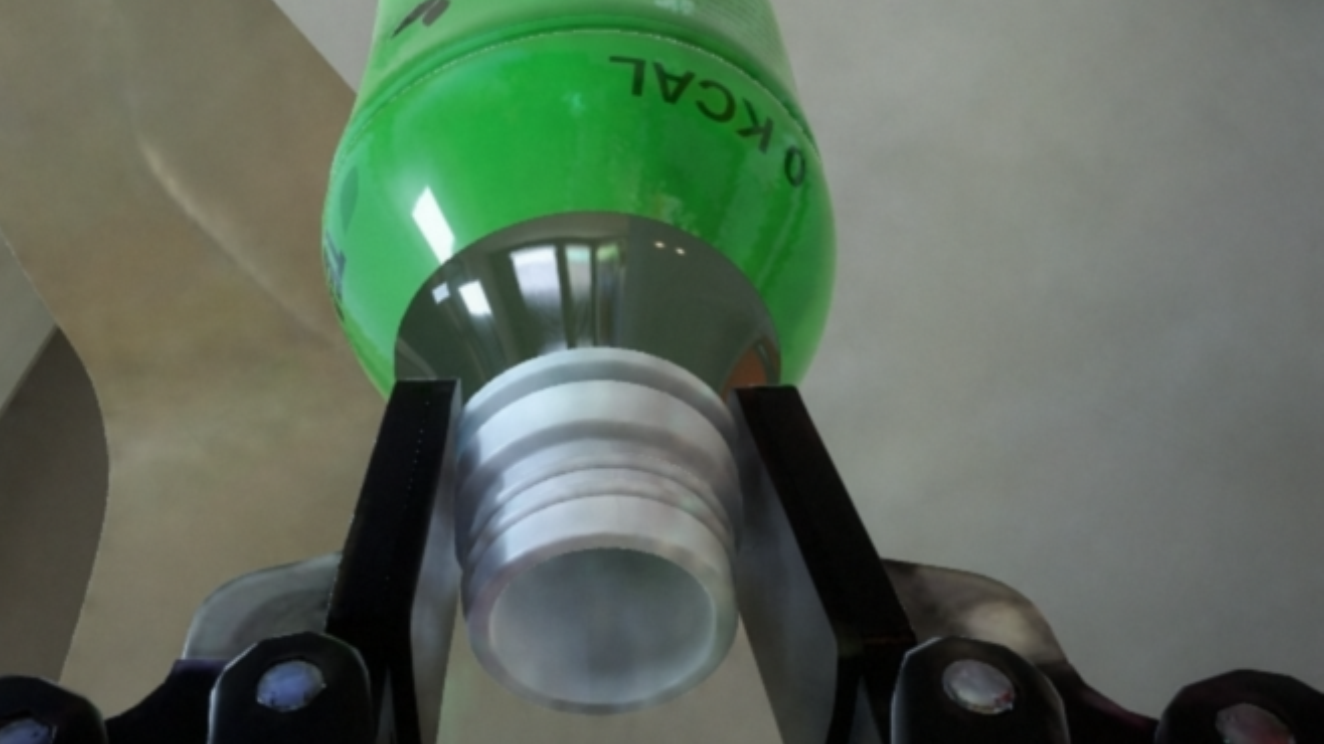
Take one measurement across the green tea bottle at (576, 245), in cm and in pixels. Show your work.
Actual span ≈ 6.1 cm
Edge pixels: (338, 321), (822, 168)
Span in pixels = √((822 - 338)² + (321 - 168)²) = 508 px
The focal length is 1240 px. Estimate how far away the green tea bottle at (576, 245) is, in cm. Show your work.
Distance = focal length × actual span / span in pixels = 1240 × 6.1 / 508 = 14.9 cm
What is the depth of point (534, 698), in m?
0.118
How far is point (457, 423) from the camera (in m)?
0.126
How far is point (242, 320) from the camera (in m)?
0.759
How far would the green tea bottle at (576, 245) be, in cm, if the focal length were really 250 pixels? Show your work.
Distance = focal length × actual span / span in pixels = 250 × 6.1 / 508 = 3.0 cm
